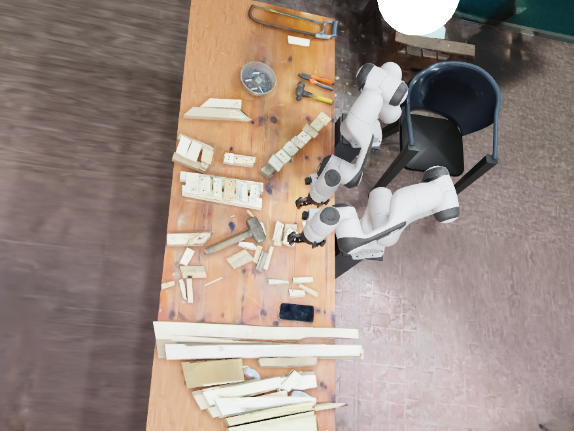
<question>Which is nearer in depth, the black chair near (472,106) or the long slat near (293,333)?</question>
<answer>The long slat is closer to the camera.</answer>
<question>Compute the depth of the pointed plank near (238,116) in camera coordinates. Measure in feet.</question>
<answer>Somewhere near 9.6 feet.</answer>
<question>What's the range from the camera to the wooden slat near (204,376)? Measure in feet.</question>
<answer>The camera is 8.2 feet from the wooden slat near (204,376).</answer>
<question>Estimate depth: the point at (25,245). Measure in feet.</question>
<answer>That's 10.6 feet.</answer>
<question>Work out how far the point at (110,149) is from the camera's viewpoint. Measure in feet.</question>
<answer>Roughly 11.6 feet from the viewpoint.</answer>
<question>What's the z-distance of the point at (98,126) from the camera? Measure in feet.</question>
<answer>It's roughly 11.7 feet from the lens.</answer>
